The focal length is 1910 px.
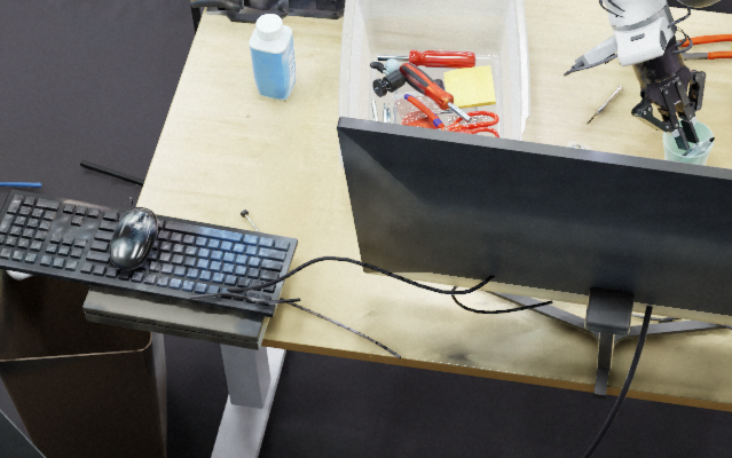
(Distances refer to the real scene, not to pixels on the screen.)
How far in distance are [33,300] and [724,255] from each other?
4.965 ft

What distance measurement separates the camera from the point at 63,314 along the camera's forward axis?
137.43 inches

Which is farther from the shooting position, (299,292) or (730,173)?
(299,292)

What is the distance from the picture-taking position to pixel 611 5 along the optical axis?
8.947 feet

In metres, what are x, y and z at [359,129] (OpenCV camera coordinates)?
(-0.008, -0.121, 2.327)

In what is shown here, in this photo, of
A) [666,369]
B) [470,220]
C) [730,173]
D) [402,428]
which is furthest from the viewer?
[402,428]

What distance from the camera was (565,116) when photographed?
9.755 ft

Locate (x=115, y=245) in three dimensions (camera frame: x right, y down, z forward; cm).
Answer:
(-35.6, 2.4, 272.9)

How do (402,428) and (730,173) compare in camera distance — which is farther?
(402,428)

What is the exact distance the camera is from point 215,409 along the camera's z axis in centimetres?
360.3

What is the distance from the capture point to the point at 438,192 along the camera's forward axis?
2379mm

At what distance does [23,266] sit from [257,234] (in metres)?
0.337

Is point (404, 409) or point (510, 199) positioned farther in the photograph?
point (404, 409)

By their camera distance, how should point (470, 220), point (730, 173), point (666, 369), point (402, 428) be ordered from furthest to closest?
point (402, 428)
point (666, 369)
point (470, 220)
point (730, 173)

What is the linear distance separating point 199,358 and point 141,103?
0.676 meters

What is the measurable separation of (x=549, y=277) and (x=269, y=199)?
54.7 cm

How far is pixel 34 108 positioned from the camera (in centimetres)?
408.5

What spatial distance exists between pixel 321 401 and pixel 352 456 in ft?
0.443

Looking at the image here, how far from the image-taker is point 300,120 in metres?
2.988

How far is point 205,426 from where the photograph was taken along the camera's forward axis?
140.99 inches

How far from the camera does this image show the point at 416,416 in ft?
11.731

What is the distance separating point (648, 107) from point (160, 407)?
1101mm

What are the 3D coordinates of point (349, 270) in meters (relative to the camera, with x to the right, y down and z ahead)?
(-0.023, 0.061, 2.806)
